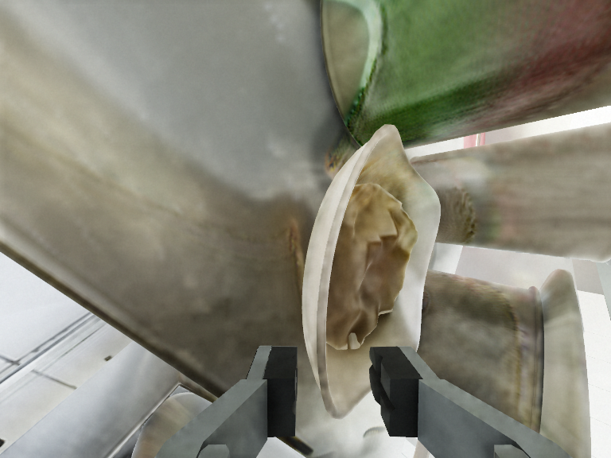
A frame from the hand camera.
[INFO] the spot at pixel (305, 326) sideways distance from gripper: Left by 11 mm
[INFO] gripper translation to the spot at pixel (412, 264): Right by 93 mm; up by 14 mm; forward by 107 mm
[INFO] end effector tip to the spot at pixel (332, 365) distance: 53 mm
[INFO] gripper advance to level with the spot at pixel (305, 326): 12 mm
